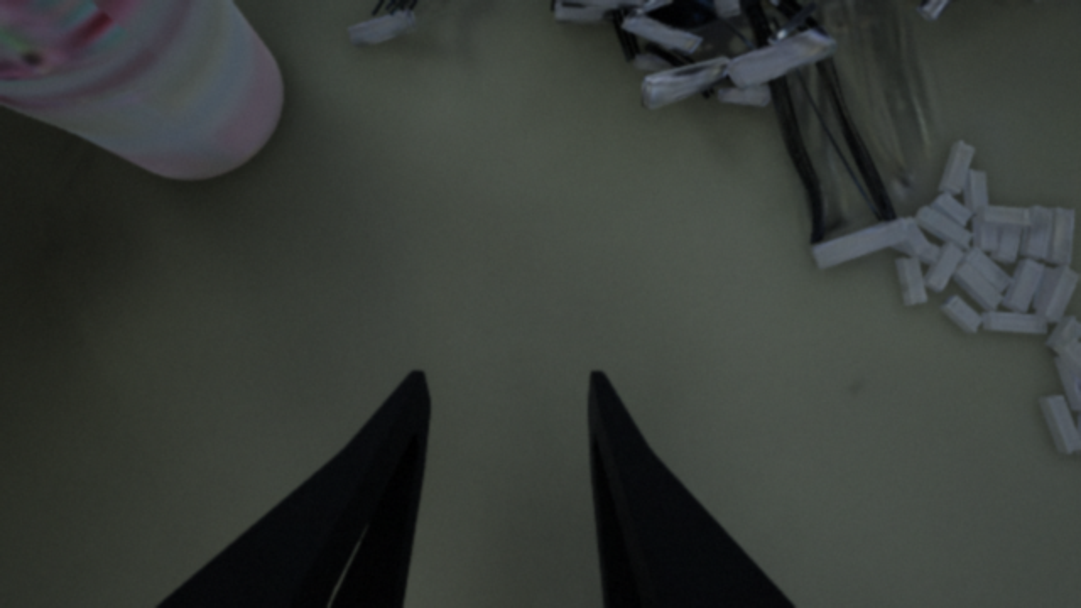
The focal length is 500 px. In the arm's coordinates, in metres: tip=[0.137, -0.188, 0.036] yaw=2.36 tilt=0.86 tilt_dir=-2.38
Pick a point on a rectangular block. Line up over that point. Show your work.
Rectangular block: pixel (1061, 274)
Where the gripper would land: (514, 381)
Offset right in the image ≈ 0.243 m
Offset up in the image ≈ 0.047 m
Image right, in the arm's axes = (cos(yaw), sin(yaw)) = (cos(2.36), sin(2.36)) = (-0.710, 0.704)
Image up, in the arm's axes = (-sin(yaw), cos(yaw)) = (-0.704, -0.710)
Move = offset right · image right + offset up · image up = 0.243 · (-0.710, 0.704) + 0.047 · (-0.704, -0.710) = (-0.206, 0.138) m
Goal = tip + move = (0.137, -0.188) + (-0.206, 0.138) = (-0.069, -0.050) m
Distance to move = √((-0.206)² + 0.138²) = 0.248 m
Lined up to begin with (within 0.02 m)? 0.248 ≥ 0.02, so no
